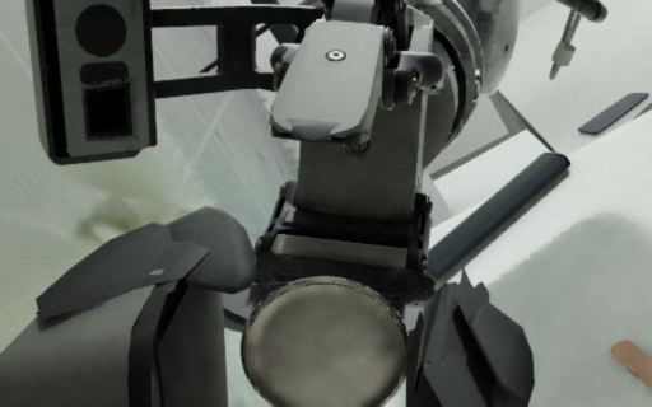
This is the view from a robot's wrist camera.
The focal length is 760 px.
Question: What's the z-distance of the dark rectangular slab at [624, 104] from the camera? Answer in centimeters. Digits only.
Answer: 134.1

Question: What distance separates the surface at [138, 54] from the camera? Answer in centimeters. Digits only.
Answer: 26.2

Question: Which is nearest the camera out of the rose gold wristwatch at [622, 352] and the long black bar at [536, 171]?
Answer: rose gold wristwatch

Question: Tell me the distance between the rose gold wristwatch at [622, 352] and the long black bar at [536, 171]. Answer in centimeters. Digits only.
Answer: 23.4

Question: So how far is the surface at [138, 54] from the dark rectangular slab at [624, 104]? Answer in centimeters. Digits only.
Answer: 123.6

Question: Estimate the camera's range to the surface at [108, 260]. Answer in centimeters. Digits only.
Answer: 9.4

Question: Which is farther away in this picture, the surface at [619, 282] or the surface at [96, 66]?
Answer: surface at [619, 282]

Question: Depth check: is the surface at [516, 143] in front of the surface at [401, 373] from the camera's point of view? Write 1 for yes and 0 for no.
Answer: 0

